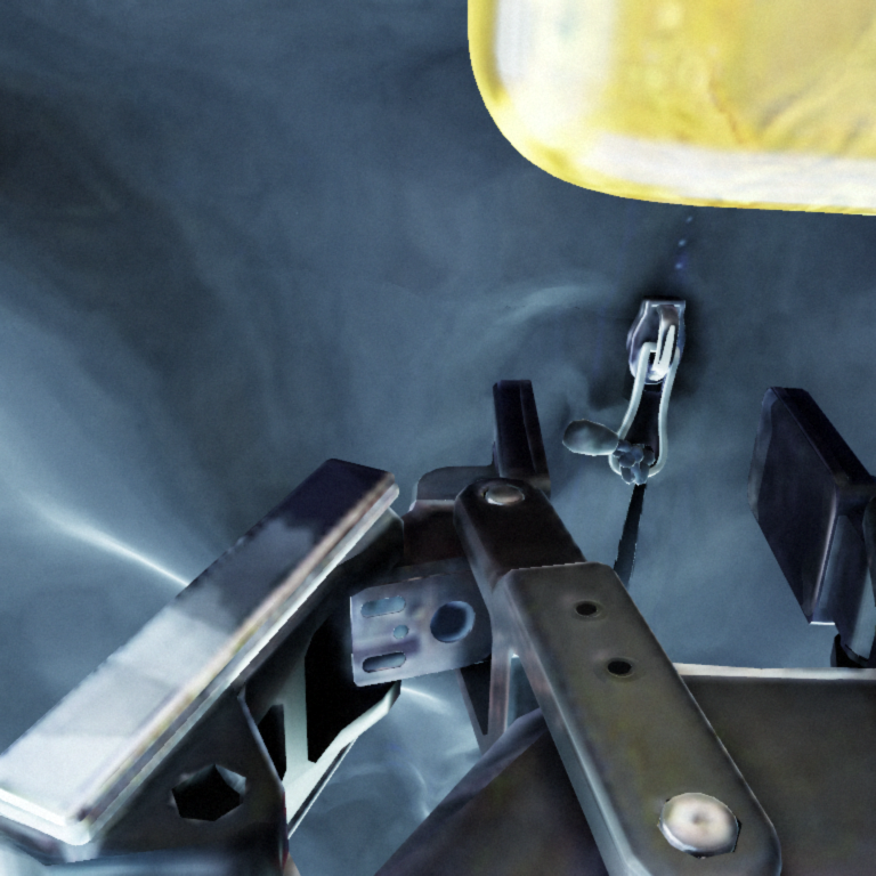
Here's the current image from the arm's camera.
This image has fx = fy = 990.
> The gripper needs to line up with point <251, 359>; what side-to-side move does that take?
left 69 millimetres
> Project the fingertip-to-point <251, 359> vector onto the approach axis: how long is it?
7 millimetres
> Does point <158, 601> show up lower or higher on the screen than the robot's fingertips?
lower
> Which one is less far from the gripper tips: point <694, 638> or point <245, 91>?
point <694, 638>
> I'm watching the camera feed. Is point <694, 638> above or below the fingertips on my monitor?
below
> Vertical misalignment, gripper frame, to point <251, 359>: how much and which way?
up 10 millimetres
